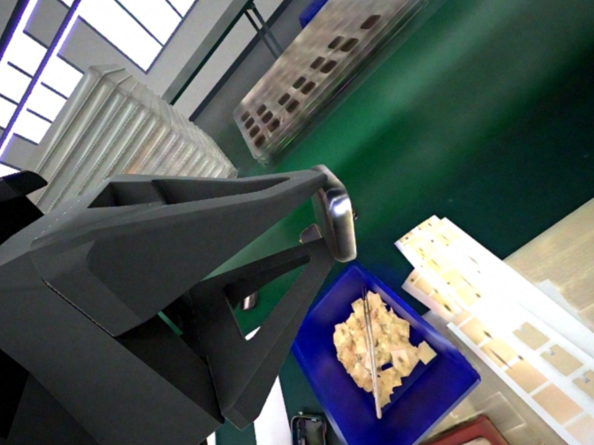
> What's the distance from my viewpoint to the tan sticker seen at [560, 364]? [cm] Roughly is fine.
15
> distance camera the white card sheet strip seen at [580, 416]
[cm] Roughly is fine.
14
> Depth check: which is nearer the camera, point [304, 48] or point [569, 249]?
point [569, 249]
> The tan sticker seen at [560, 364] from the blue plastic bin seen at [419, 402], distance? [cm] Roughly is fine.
11
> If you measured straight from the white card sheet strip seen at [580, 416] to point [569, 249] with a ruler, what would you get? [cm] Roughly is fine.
12
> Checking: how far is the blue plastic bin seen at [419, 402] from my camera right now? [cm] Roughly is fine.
17
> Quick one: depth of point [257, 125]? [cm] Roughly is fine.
56
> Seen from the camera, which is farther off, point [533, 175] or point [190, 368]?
point [533, 175]
